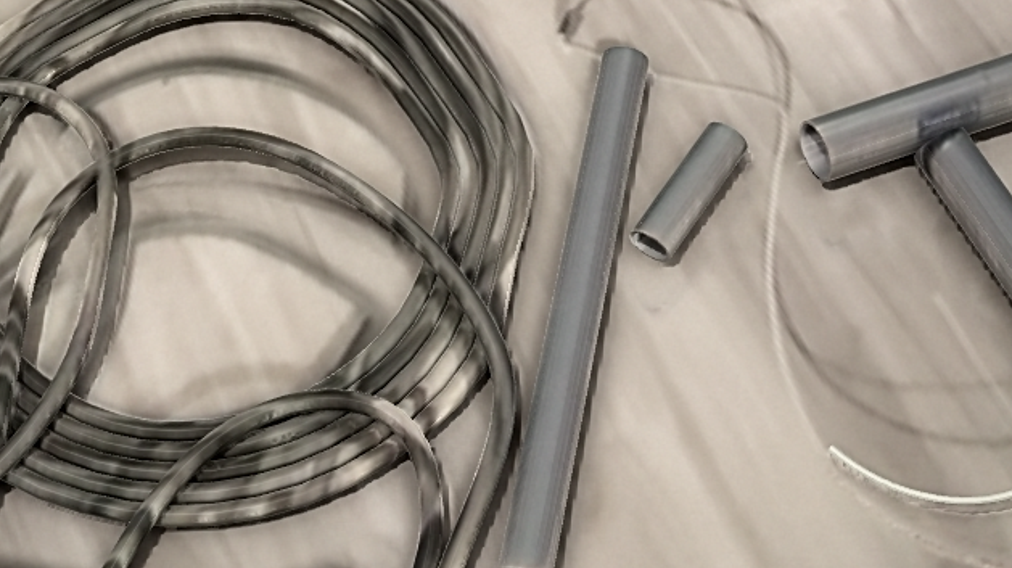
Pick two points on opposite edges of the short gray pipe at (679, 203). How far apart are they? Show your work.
Actual size: about 7.9 cm
Opposite edges: (644, 254), (732, 129)
Size in pixels = sqrt((732 - 644)^2 + (254 - 129)^2) = 153 px
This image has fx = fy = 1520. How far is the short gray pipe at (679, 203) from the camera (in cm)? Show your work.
Depth = focal length * actual size / size in pixels = 1520 * 7.9 / 153 = 78.5 cm
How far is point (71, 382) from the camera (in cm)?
75.8
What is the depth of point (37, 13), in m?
0.870
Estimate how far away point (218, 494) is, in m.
0.733
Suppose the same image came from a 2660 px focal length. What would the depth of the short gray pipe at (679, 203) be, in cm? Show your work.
Depth = focal length * actual size / size in pixels = 2660 * 7.9 / 153 = 137.3 cm
